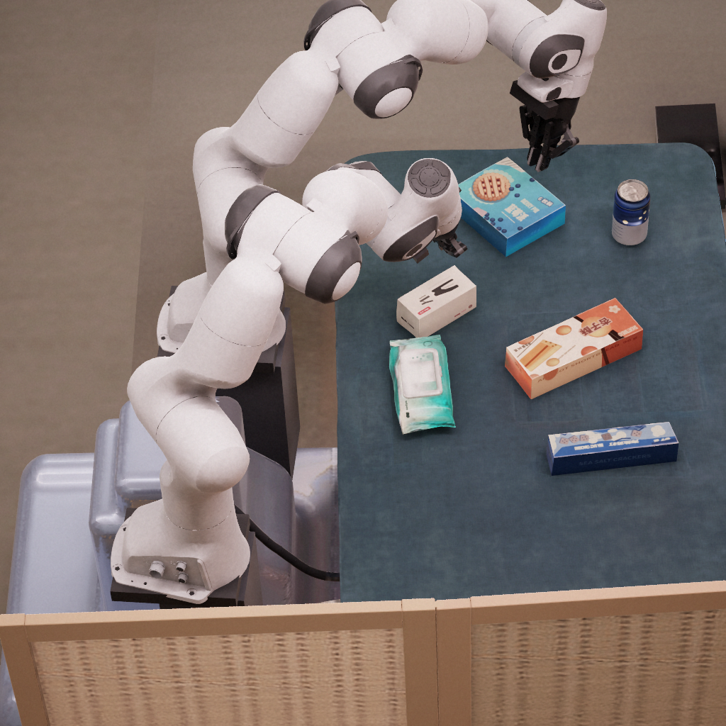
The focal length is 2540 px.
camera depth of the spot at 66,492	4.68 metres.
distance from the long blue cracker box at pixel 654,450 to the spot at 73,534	1.11 metres.
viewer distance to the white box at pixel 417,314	4.38 metres.
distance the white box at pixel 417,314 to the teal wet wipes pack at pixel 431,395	0.18 metres.
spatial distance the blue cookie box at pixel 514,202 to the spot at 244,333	1.00 metres.
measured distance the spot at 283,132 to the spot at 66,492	0.98 metres.
